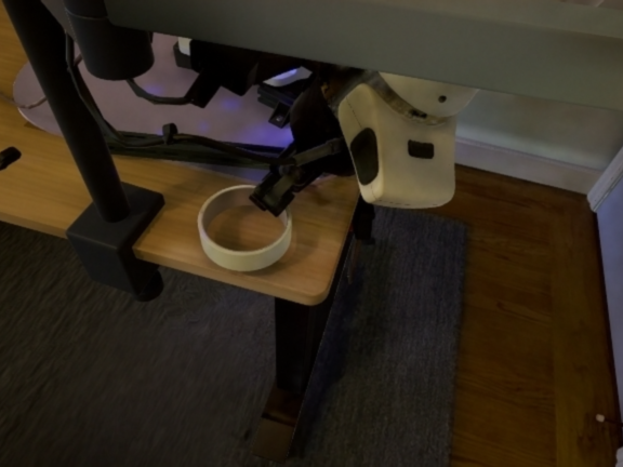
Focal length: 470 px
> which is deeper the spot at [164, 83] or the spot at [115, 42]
It would be the spot at [164, 83].
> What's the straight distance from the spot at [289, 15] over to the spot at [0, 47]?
approx 68.3 cm
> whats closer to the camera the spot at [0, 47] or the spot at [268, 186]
The spot at [268, 186] is the nearer one.
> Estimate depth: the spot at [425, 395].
Approximately 118.5 cm.
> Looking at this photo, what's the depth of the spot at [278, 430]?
Approximately 104.1 cm.
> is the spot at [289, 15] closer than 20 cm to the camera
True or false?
true
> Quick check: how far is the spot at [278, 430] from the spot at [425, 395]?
Looks like 38.8 cm.
